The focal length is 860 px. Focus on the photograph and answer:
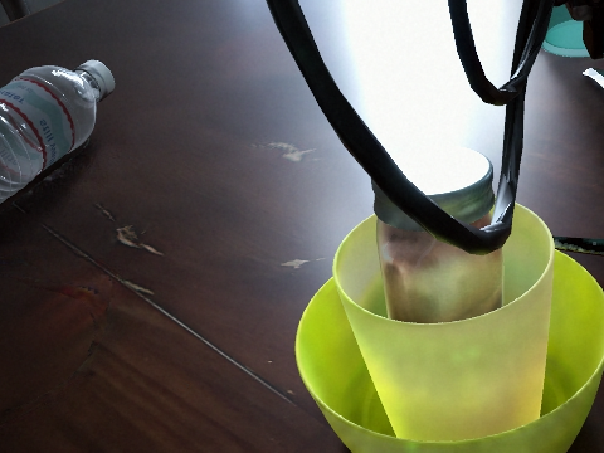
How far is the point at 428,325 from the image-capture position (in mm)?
267

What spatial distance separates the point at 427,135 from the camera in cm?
54.9

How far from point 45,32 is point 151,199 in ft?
1.358

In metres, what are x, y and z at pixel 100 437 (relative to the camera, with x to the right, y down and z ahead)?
(-0.089, 0.093, 0.384)

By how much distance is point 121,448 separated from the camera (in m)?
0.376

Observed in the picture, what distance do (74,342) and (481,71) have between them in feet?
1.015

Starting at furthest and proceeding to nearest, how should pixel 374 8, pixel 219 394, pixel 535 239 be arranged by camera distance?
pixel 374 8, pixel 219 394, pixel 535 239

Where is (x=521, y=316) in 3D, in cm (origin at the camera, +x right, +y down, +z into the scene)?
(7.0, 2.9, 27.2)

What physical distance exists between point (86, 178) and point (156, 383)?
0.232 meters

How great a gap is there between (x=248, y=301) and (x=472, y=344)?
0.191m

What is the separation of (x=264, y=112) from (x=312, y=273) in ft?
0.677

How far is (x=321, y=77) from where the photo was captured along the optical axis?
0.463ft

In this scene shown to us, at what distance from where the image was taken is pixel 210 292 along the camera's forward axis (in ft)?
1.499

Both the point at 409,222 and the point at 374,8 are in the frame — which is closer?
the point at 409,222

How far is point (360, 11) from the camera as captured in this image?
75.5 cm

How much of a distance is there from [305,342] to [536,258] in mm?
95

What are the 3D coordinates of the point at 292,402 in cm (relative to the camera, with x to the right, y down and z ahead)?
(-0.4, 7.7, 37.7)

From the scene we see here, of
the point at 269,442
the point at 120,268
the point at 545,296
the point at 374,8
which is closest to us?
the point at 545,296

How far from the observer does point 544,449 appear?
11.47 inches

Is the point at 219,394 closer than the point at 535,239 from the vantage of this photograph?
No

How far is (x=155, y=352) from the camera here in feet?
1.394

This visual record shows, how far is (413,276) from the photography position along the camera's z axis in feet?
0.949

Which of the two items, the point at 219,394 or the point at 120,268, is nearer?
the point at 219,394
